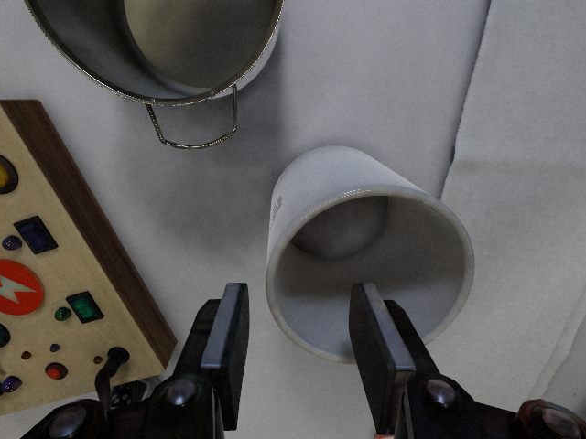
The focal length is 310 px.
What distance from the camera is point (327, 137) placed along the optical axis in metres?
0.195

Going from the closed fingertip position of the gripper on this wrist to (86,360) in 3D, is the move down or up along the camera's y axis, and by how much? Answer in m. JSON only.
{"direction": "down", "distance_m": 0.071}

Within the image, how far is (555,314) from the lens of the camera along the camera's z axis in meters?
0.248

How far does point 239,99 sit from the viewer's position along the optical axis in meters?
0.184

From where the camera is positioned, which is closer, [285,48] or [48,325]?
[285,48]

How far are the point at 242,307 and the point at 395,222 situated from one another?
13.3 centimetres

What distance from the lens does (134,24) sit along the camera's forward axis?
0.166 m

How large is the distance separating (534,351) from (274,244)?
27.1 centimetres

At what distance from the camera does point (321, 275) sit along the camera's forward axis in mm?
195

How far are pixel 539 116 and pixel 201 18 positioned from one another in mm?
206

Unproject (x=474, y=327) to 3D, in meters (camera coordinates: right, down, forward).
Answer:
(0.145, 0.087, 0.251)

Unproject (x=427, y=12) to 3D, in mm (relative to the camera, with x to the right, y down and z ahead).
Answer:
(74, -114, 172)

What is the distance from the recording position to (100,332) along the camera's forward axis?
20.6 centimetres

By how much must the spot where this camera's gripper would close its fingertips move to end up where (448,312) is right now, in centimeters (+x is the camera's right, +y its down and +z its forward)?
(6.2, 0.9, 2.3)

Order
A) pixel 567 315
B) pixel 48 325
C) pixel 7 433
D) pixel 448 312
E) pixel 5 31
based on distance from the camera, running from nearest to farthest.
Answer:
1. pixel 448 312
2. pixel 5 31
3. pixel 48 325
4. pixel 567 315
5. pixel 7 433

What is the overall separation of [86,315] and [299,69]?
8.10 inches

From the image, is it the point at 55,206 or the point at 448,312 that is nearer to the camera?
the point at 448,312

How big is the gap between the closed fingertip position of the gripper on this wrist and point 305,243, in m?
0.108

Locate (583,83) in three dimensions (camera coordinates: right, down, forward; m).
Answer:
(0.170, -0.080, 0.186)

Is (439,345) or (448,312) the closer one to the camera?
(448,312)

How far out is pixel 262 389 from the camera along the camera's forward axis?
27.2cm

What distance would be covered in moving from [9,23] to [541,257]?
366mm

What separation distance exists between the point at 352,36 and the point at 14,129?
18.7 centimetres

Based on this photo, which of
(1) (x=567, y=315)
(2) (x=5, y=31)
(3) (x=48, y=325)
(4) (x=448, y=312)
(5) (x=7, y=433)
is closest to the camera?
(4) (x=448, y=312)

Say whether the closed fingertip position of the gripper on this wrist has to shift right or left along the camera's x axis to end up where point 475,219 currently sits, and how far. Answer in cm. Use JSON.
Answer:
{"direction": "right", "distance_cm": 12.3}

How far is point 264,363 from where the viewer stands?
0.857 ft

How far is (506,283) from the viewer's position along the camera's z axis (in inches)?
9.32
